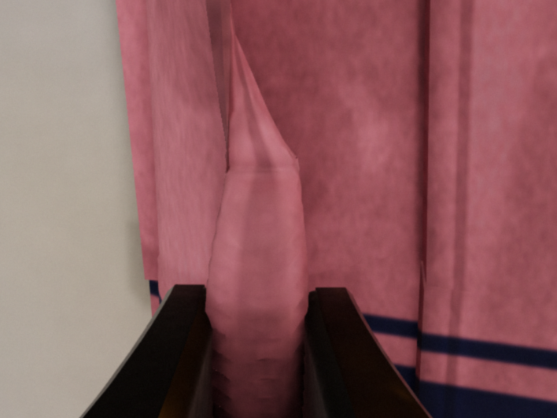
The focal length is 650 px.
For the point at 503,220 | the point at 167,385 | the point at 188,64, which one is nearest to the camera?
the point at 167,385

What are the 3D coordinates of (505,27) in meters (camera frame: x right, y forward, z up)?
(0.042, 0.122, 0.034)

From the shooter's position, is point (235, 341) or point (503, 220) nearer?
point (235, 341)

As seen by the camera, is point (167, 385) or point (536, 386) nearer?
point (167, 385)

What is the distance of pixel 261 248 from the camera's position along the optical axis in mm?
78

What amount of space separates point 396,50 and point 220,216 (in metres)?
0.068

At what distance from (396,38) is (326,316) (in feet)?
0.239

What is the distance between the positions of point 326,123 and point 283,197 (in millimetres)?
61

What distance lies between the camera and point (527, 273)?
0.437 ft

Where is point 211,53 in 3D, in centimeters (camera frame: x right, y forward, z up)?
(-1.0, 10.1, 2.4)

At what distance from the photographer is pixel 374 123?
139 mm

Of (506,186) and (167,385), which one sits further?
(506,186)

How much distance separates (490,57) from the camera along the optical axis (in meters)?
0.124

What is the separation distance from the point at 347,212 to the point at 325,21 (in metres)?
0.041

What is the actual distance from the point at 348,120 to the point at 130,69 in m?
0.051

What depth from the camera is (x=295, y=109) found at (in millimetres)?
141

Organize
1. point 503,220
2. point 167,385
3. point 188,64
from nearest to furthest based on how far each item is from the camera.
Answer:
point 167,385
point 188,64
point 503,220

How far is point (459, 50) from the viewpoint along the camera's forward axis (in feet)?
0.412

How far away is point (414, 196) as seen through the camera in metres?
0.141

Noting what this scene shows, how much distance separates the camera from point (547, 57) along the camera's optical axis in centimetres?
12.1

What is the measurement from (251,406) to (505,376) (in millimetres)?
83

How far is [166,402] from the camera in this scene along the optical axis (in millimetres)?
63

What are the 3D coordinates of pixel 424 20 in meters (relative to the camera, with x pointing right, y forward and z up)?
(0.029, 0.131, 0.038)
